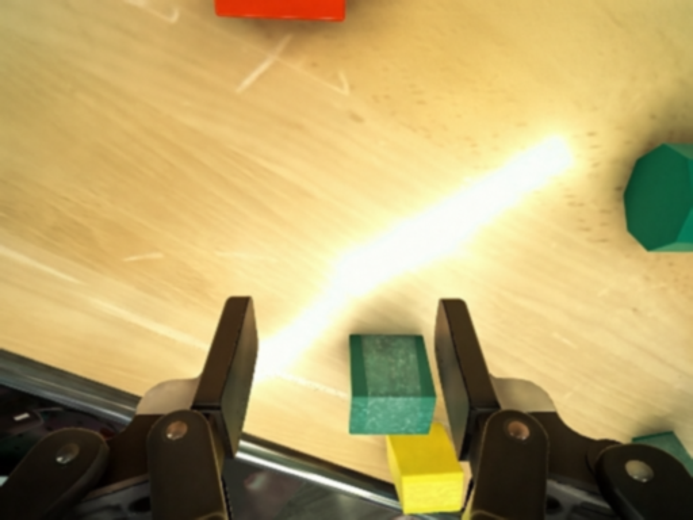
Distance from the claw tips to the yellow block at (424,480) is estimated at 15.6 cm.
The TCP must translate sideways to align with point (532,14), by 6.1 cm right.
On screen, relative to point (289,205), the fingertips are lower.
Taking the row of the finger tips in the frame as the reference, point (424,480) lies below it.
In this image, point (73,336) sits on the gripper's left.
